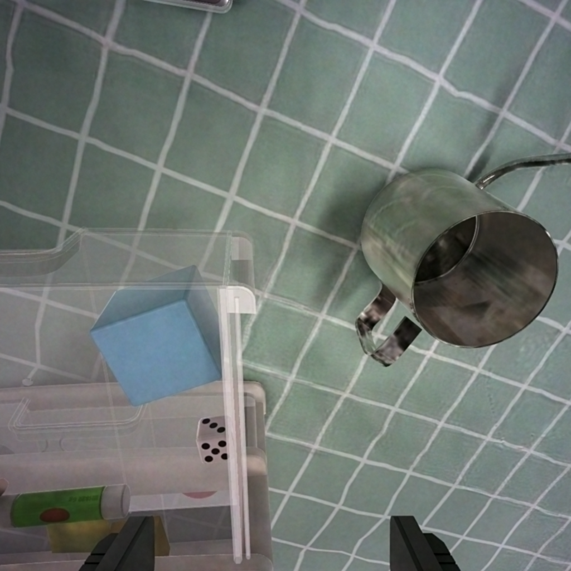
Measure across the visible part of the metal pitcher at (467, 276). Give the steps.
Real size ≈ 8.6 cm
Edges: (455, 173), (476, 347)
Size in pixels = sqrt((476 - 455)^2 + (347 - 173)^2) = 175 px
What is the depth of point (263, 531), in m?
0.211
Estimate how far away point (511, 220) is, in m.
0.221
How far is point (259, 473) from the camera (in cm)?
24.0
